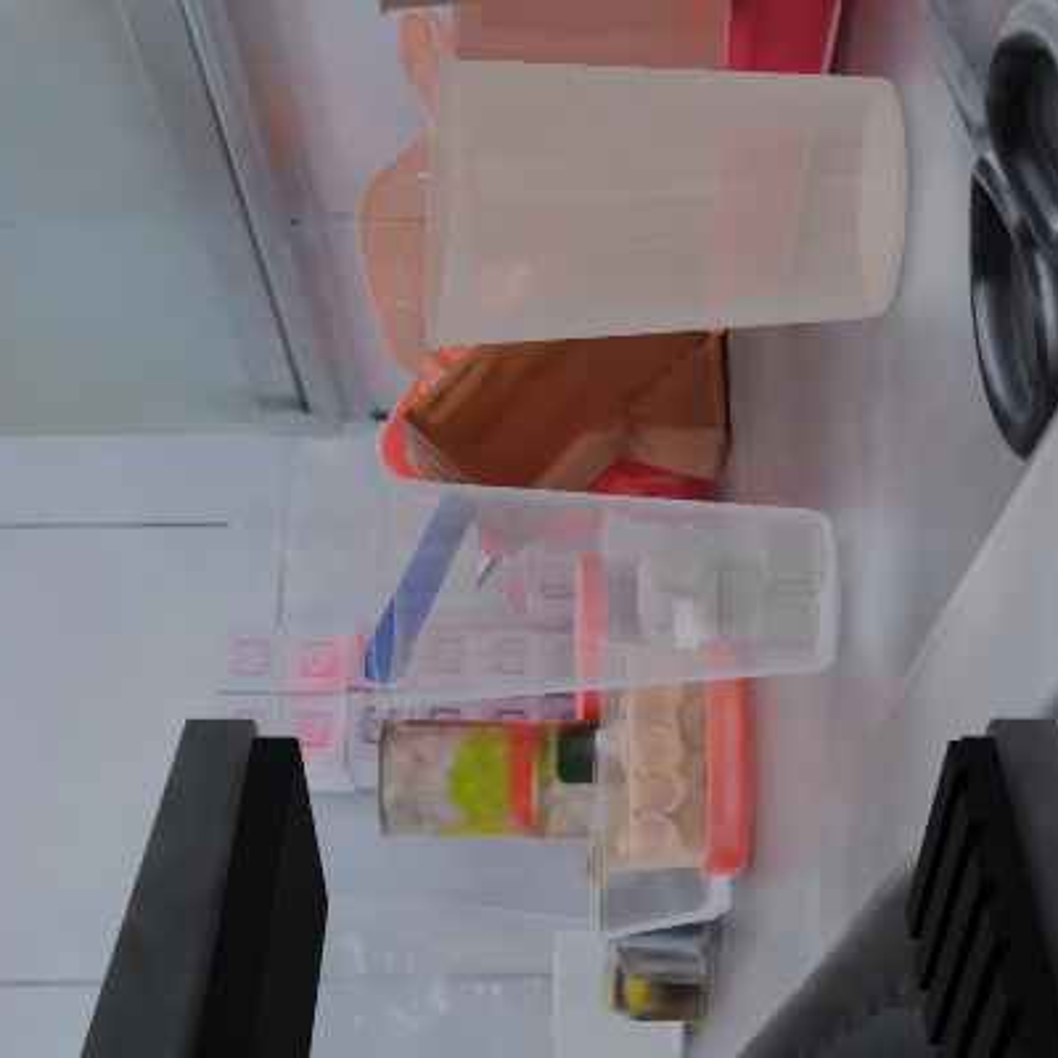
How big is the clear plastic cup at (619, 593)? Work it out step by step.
Physical span: about 16.1 cm
Edge pixels: (368, 593), (840, 593)
Apparent span = 840 - 368 = 472 px
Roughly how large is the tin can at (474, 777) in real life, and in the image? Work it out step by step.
Physical span: about 11.1 cm
Edge pixels: (378, 777), (542, 777)
Apparent span = 542 - 378 = 164 px
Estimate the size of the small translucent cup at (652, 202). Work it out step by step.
Physical span: about 13.0 cm
Edge pixels: (426, 202), (907, 202)
Apparent span = 907 - 426 = 481 px
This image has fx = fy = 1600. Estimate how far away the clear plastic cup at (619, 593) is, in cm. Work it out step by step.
Distance = focal length * physical span / apparent span = 1600 * 16.1 / 472 = 54.6 cm
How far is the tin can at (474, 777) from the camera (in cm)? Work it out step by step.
Distance = focal length * physical span / apparent span = 1600 * 11.1 / 164 = 108.3 cm
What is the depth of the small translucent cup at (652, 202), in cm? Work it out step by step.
Distance = focal length * physical span / apparent span = 1600 * 13.0 / 481 = 43.2 cm
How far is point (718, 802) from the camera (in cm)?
83.1
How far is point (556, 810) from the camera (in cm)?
109.7
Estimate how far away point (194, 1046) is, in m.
0.089
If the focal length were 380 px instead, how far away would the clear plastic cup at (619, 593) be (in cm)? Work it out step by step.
Distance = focal length * physical span / apparent span = 380 * 16.1 / 472 = 13.0 cm
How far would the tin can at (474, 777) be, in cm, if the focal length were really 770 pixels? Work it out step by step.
Distance = focal length * physical span / apparent span = 770 * 11.1 / 164 = 52.1 cm
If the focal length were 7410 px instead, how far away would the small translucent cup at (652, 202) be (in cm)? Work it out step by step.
Distance = focal length * physical span / apparent span = 7410 * 13.0 / 481 = 200.3 cm
